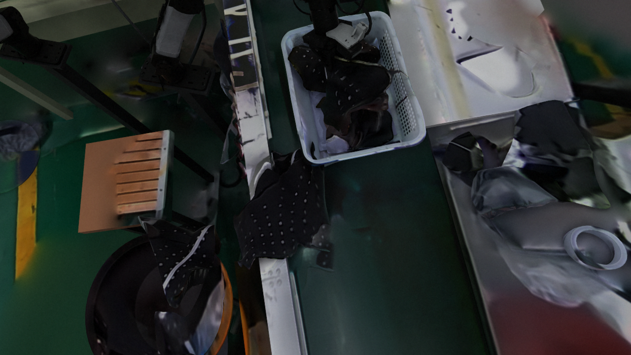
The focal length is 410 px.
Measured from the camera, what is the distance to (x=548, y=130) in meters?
1.048

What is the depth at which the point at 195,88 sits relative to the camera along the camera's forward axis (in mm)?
1132

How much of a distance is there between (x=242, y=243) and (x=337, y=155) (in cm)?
34.0

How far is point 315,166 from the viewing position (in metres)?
1.011

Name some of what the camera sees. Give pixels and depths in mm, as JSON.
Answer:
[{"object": "pale tape roll", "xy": [569, 241], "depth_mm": 959}, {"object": "crumpled bag", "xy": [539, 188], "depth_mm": 981}, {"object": "dark grey scrap", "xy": [543, 139], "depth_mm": 1050}]

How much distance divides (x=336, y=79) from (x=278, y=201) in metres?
0.344

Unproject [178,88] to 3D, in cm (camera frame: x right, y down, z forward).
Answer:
(-38.2, -24.7, 114.8)

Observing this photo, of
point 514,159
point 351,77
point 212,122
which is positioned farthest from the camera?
point 212,122

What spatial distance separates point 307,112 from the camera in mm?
1118

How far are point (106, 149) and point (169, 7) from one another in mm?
723

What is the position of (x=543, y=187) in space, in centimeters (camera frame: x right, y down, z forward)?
(54.9, 2.3, 98.7)

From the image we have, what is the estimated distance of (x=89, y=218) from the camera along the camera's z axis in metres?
1.342

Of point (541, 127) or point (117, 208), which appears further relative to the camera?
point (117, 208)

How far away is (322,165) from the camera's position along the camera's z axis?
1.018m

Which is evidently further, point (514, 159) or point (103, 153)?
point (103, 153)

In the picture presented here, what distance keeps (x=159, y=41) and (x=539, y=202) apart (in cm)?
96.9

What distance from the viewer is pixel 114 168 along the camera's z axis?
1.373m

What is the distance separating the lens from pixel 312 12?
0.877m
